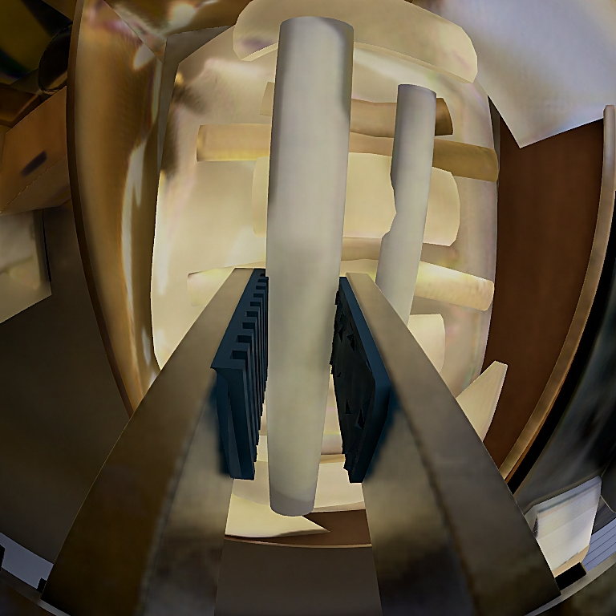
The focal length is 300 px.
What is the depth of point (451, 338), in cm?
14.5
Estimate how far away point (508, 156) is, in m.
0.151
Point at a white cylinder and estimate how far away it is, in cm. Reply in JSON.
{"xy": [290, 228], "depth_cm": 6.0}
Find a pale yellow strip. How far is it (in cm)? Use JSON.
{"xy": [435, 283], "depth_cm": 11.6}
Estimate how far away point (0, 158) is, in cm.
41.8
